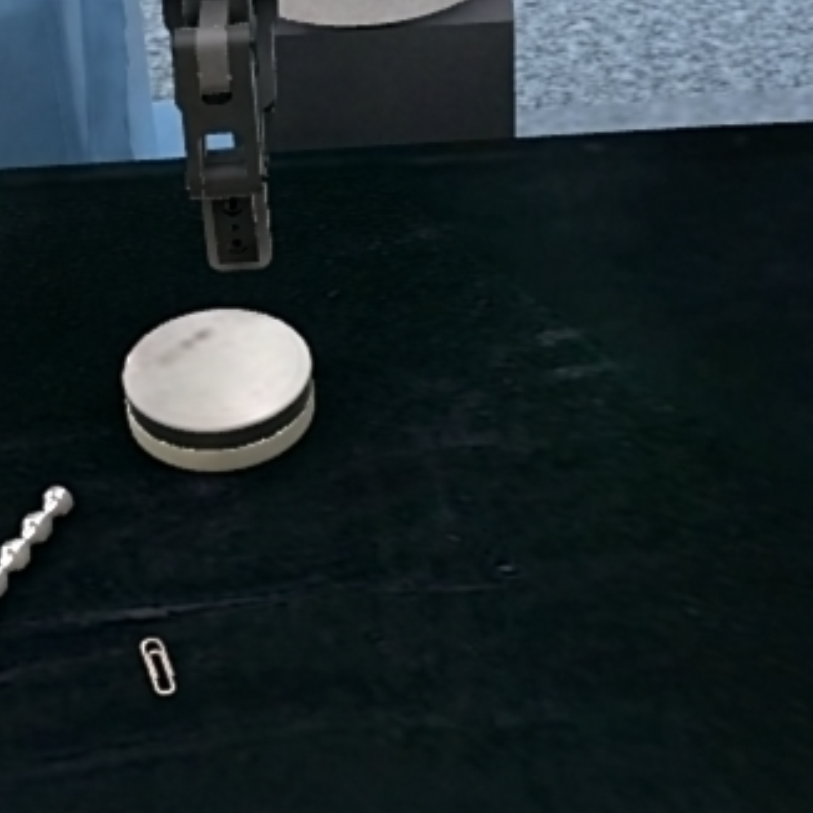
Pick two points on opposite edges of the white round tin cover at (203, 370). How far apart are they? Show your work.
Real span ~ 7.3 cm
Edges: (125, 370), (311, 370)
Span in pixels = 311 - 125 = 186 px
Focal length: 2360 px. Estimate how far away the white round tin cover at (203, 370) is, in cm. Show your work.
Depth = focal length * real span / span in pixels = 2360 * 7.3 / 186 = 92.6 cm
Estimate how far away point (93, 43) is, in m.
1.34
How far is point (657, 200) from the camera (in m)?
1.00
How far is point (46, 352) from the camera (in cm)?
98.0
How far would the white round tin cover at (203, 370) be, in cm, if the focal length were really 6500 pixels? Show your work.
Depth = focal length * real span / span in pixels = 6500 * 7.3 / 186 = 255.1 cm
